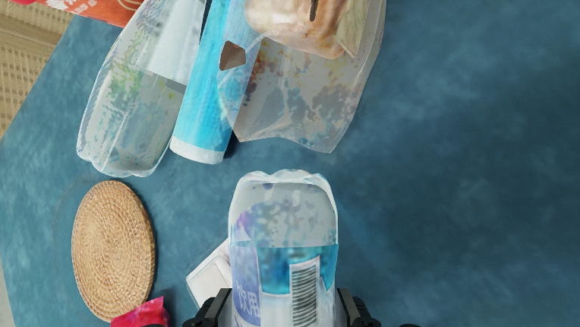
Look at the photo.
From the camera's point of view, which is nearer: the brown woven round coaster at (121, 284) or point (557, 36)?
point (557, 36)

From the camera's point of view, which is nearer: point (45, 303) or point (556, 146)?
point (556, 146)

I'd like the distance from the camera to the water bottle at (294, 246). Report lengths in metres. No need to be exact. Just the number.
0.15

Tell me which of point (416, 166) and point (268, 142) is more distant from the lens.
point (268, 142)

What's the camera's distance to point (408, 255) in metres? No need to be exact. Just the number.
0.20

